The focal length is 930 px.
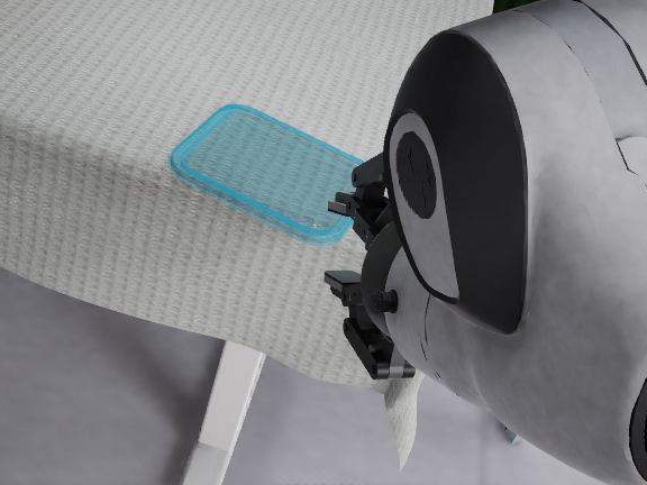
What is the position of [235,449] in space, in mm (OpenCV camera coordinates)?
(-132, 309, 1384)

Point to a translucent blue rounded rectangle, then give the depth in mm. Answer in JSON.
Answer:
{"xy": [272, 168], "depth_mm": 710}

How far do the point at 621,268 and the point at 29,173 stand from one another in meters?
0.512

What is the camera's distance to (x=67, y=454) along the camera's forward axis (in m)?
1.305

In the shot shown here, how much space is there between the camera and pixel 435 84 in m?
0.323

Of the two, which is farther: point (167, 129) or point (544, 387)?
point (167, 129)

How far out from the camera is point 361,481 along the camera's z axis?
4.597ft

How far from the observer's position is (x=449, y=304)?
34.8cm

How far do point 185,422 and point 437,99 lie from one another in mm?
1150

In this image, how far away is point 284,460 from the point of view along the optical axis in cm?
139.2

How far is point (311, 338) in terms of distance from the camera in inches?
29.39

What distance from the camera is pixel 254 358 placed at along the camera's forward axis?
1.204 metres

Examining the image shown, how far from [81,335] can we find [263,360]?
0.292 meters

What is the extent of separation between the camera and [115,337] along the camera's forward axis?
1.480 meters

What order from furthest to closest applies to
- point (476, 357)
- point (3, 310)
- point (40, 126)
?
point (3, 310) > point (40, 126) > point (476, 357)

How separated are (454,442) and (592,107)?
1.255m

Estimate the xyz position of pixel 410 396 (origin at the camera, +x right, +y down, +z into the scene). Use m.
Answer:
(0.070, 0.124, 0.752)

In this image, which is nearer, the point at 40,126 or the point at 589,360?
the point at 589,360
